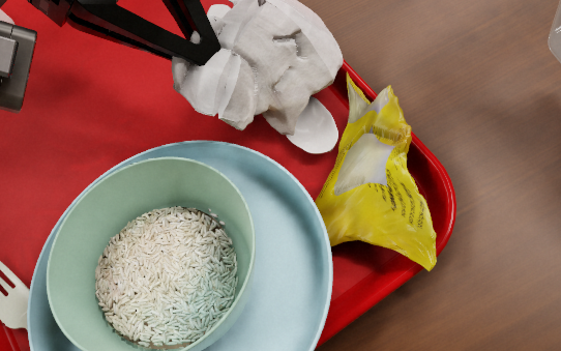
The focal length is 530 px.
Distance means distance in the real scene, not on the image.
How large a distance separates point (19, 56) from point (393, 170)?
21.1 cm

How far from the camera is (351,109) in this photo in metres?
0.357

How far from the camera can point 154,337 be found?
0.302m

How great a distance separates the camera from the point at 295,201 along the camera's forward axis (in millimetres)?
334

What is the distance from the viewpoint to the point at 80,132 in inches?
15.47

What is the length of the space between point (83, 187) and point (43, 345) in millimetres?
112

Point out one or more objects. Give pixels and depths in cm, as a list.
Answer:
- light green bowl (82, 258): 31.7 cm
- white crumpled napkin (267, 76): 32.7 cm
- yellow crumpled wrapper (358, 183): 32.5 cm

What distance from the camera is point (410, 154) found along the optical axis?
34.4cm

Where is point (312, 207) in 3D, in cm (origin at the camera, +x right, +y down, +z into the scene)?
(1.9, 1.9, 31.5)

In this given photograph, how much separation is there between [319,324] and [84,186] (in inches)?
7.77

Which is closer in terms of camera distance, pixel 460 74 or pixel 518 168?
pixel 518 168

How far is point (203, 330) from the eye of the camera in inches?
11.92

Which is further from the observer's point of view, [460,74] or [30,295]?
[460,74]

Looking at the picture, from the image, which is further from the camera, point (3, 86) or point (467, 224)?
point (467, 224)

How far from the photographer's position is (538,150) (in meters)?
0.347

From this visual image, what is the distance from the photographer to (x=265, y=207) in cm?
34.2

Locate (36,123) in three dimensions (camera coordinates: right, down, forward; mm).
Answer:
(-185, -39, 401)

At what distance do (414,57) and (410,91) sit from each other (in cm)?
2.9
